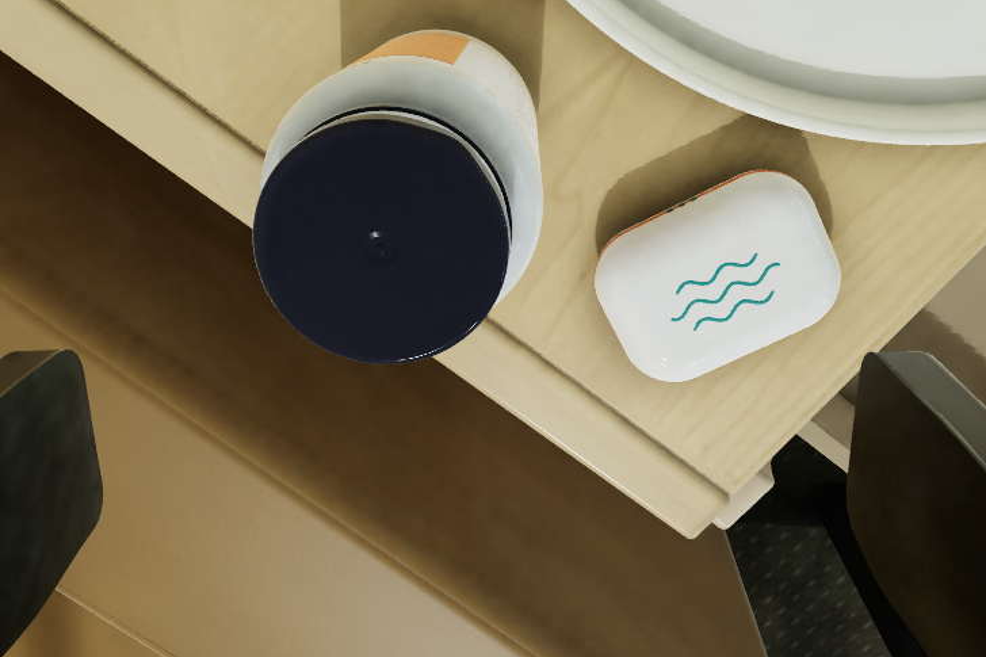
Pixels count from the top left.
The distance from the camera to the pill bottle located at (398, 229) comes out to 0.136 m.
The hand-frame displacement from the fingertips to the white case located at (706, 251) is 0.051 m right, 0.015 m down and 0.109 m forward.
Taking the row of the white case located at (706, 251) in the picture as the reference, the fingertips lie below it.
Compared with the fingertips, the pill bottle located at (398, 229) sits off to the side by 0.013 m left.
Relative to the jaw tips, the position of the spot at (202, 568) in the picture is lower.
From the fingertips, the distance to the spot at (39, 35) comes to 0.176 m.
